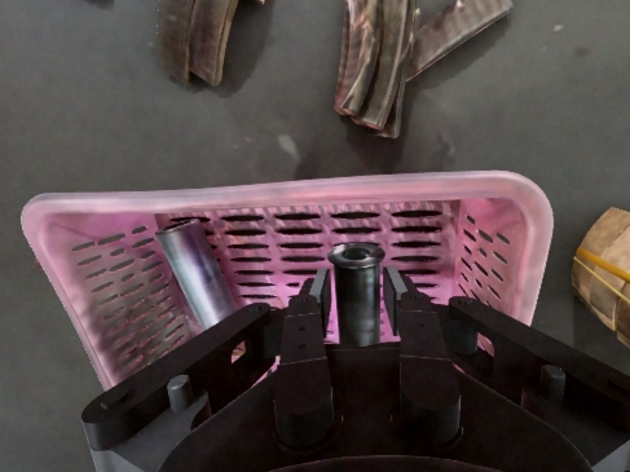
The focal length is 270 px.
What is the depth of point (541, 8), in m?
0.149
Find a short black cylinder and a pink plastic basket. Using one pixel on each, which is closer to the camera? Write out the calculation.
Short black cylinder: at (365, 300), depth ≈ 14.1 cm
Pink plastic basket: at (114, 215), depth ≈ 18.9 cm
Compare the depths: 14.1 < 18.9
Answer: short black cylinder
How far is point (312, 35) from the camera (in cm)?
16.6
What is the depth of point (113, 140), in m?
0.204
